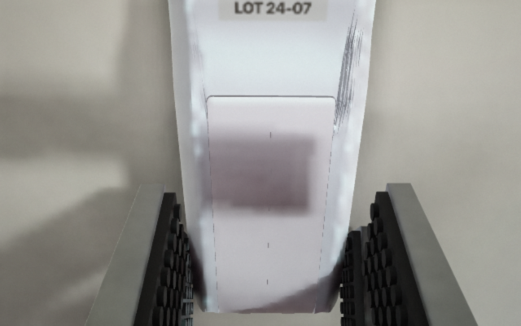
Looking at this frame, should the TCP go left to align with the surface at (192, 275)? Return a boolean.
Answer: true
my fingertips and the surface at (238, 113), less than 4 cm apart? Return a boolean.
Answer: true
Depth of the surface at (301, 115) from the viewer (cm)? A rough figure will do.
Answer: approximately 11 cm
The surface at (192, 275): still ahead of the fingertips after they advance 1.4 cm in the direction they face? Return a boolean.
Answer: true
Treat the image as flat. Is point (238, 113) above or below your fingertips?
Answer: above
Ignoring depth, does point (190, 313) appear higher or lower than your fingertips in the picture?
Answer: lower
